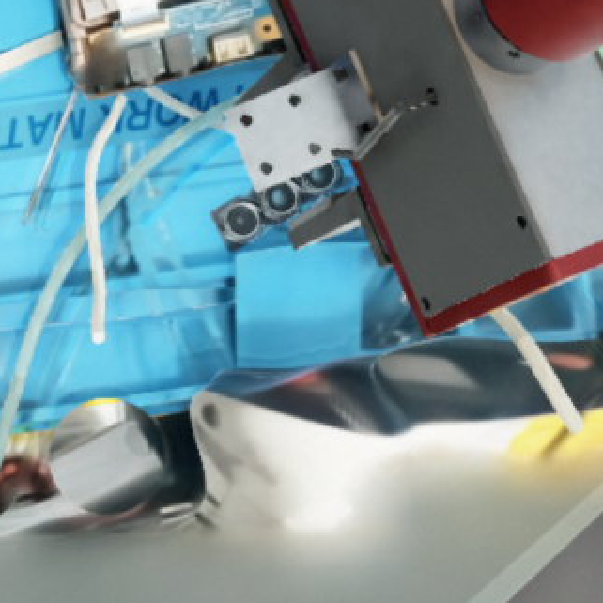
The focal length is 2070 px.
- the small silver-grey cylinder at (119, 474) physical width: 4 centimeters
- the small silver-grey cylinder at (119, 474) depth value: 75 centimeters
